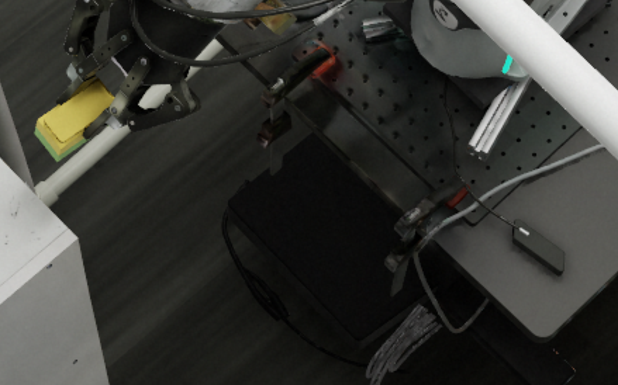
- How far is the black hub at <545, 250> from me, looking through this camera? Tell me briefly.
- Somewhere near 2.28 m.
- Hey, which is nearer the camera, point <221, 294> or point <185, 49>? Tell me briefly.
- point <185, 49>
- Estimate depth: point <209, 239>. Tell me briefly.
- Approximately 3.25 m.
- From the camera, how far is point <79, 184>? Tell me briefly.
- Roughly 3.27 m.
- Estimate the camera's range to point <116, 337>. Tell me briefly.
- Estimated at 3.18 m.
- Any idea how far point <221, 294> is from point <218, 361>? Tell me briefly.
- About 0.11 m, straight-line.
